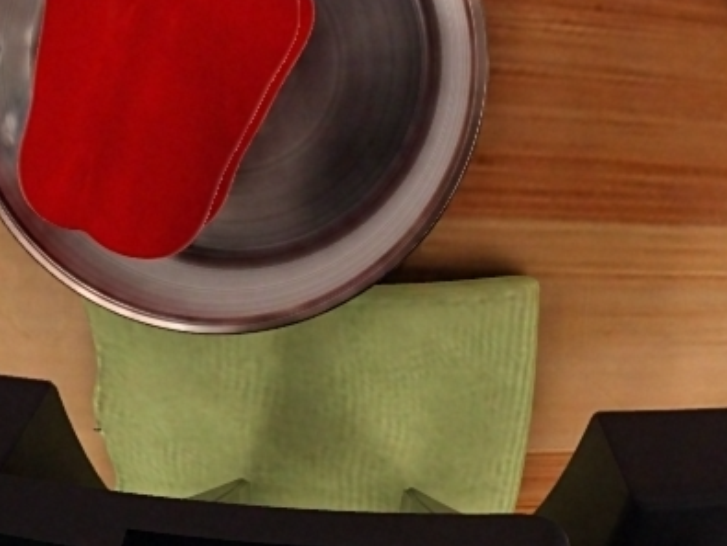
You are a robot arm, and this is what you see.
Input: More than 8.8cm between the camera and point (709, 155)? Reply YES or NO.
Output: YES
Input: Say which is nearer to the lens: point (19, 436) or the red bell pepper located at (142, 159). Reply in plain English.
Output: In the comparison between point (19, 436) and the red bell pepper located at (142, 159), the closer to the camera is point (19, 436).
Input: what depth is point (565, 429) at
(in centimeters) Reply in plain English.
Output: From the viewpoint of this photo, point (565, 429) is 17cm away.
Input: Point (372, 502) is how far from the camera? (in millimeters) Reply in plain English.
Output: The distance between the lens and point (372, 502) is 163mm.
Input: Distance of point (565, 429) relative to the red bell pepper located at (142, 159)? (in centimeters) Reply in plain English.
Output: The segment joining the red bell pepper located at (142, 159) and point (565, 429) has a length of 12cm.
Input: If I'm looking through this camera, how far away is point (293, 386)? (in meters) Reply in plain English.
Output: The camera sees point (293, 386) at a depth of 0.15m.
